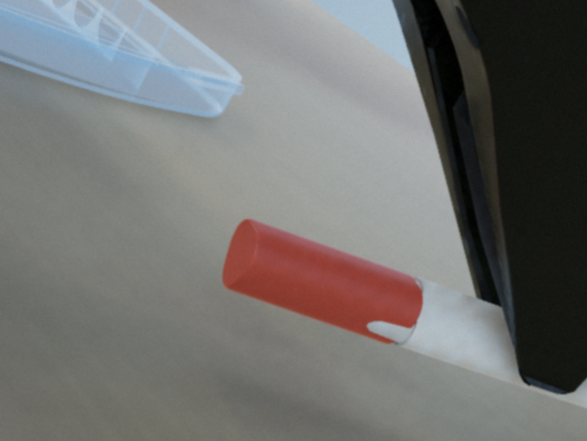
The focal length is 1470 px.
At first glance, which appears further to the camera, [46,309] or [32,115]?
[32,115]

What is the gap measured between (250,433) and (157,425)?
0.02 m

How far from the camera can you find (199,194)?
1.087 ft

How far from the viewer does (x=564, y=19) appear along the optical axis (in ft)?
0.68

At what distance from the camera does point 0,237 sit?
244 mm

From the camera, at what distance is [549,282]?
0.24 meters

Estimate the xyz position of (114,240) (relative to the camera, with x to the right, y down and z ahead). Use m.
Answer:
(-0.033, 0.004, 0.272)

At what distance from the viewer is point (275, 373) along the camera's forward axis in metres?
0.25

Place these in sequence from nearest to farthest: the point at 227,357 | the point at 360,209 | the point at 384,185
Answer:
1. the point at 227,357
2. the point at 360,209
3. the point at 384,185

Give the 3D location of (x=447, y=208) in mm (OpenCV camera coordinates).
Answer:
(49, -4, 465)

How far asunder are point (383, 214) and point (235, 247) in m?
0.17

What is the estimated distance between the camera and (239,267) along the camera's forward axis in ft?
0.79

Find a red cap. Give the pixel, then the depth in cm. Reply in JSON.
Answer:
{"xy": [382, 295], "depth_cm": 24.5}

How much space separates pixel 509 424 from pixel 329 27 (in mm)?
503

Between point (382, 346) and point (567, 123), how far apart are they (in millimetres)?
85

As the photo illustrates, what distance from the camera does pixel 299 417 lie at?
0.771 feet

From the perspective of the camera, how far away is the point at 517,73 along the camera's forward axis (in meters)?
0.21

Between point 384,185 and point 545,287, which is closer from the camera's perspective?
point 545,287
